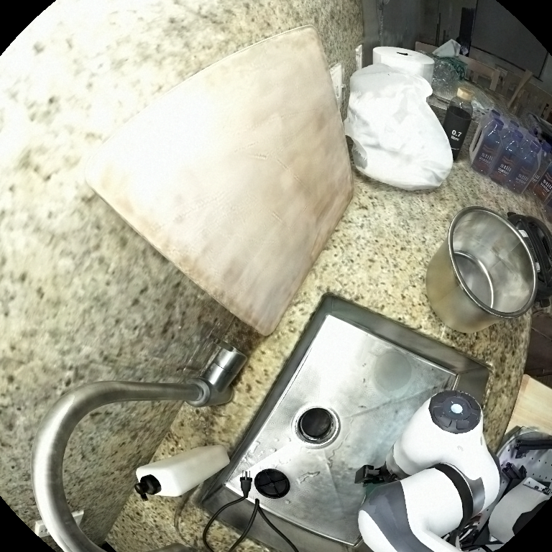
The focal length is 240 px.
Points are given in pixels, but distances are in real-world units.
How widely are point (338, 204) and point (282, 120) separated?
0.784ft

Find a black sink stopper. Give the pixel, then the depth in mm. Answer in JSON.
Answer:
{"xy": [267, 484], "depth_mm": 412}

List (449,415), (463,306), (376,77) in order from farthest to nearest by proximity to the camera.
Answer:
1. (376,77)
2. (463,306)
3. (449,415)

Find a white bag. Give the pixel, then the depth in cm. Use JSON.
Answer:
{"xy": [396, 138], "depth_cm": 39.1}

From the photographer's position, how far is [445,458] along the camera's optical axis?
17.2 cm

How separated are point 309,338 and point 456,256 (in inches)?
14.73

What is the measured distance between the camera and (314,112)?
297 millimetres

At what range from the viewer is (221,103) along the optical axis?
18.6 centimetres

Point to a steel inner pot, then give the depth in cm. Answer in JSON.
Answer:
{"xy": [489, 274], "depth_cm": 37.8}

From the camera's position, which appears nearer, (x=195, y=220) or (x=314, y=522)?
(x=195, y=220)

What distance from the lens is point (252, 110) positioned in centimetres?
21.7

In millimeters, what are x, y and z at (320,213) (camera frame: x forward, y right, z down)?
(413, 78, -110)

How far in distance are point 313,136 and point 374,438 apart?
61.2cm

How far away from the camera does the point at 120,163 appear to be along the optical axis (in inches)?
5.55

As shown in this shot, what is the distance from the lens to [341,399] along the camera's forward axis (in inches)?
19.44

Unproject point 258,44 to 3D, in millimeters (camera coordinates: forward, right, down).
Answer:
(177, -19, -249)

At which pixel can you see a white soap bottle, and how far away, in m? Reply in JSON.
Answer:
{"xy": [192, 463], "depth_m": 0.253}

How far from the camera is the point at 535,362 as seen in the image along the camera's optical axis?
0.509 metres

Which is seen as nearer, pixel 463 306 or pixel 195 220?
pixel 195 220

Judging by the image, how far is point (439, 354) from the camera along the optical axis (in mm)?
423

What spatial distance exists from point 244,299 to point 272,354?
143 mm

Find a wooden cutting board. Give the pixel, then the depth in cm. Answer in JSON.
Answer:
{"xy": [279, 157], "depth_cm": 28.0}
